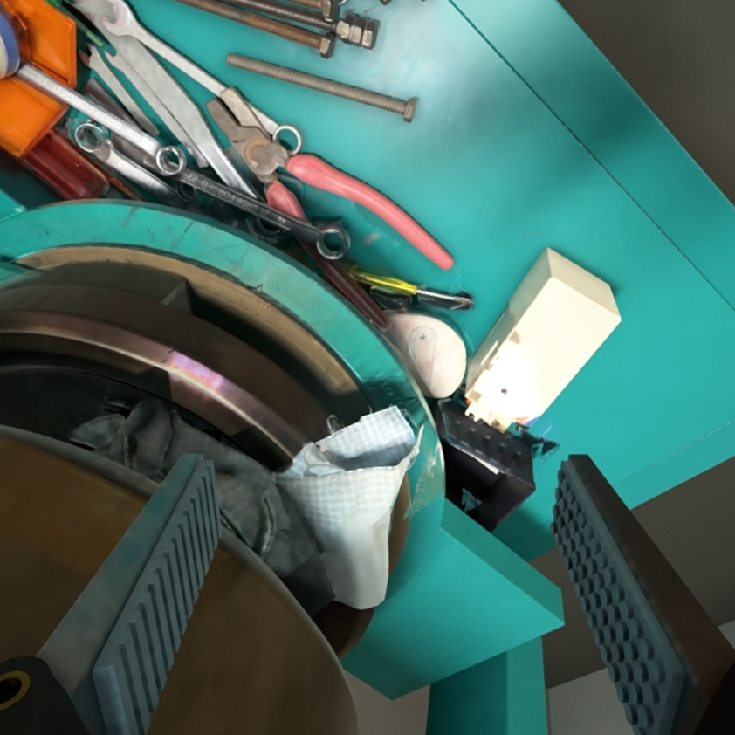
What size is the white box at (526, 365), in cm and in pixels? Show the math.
True size ≈ 16.4 cm
Edges: (487, 423), (590, 273)
Apparent size = √((590 - 487)² + (423 - 273)²) = 182 px
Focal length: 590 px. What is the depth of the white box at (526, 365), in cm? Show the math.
Depth = focal length × true size / apparent size = 590 × 16.4 / 182 = 53.2 cm
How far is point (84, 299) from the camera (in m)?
0.35
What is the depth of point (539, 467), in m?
0.62
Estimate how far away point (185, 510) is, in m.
0.13
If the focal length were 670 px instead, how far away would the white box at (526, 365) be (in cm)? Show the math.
Depth = focal length × true size / apparent size = 670 × 16.4 / 182 = 60.4 cm
